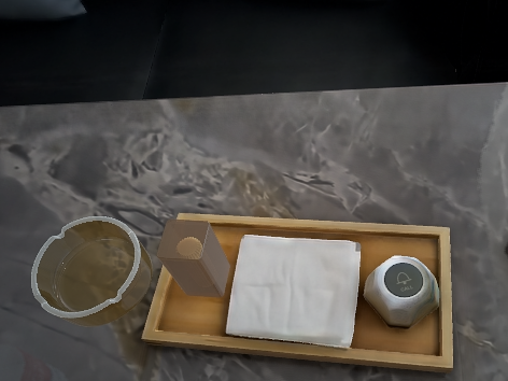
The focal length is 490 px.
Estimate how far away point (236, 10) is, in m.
1.18
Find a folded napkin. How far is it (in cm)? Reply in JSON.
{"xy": [283, 301], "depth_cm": 44.9}
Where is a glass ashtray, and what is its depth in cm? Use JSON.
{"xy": [90, 284], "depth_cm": 48.9}
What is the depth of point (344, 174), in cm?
54.8
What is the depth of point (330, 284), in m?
0.45
